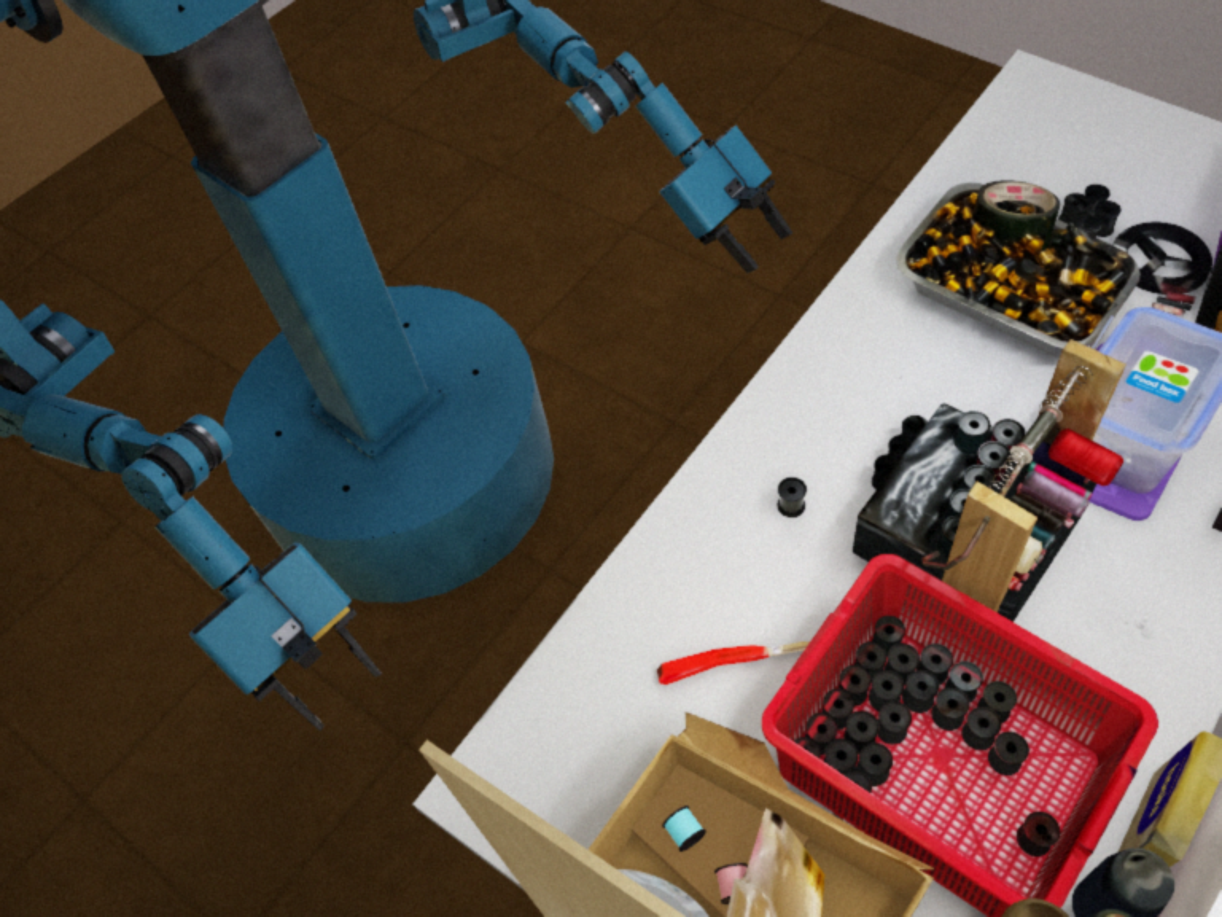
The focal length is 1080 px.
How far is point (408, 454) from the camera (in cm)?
184.1
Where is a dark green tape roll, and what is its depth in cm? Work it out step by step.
Position in the image: (998, 218)
Edges: (973, 208), (1052, 228)
Size in the image = √((1052 − 973)² + (228 − 208)²) = 81 px
Physical size ≈ 9.1 cm
Depth = focal length × physical size ÷ size in the image = 1080 × 9.1 ÷ 81 = 121.3 cm
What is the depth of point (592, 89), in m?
1.44
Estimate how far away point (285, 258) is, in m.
1.49
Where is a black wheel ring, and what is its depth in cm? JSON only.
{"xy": [1205, 258], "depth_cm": 129.8}
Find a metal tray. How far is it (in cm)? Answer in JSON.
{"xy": [1025, 330], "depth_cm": 122.2}
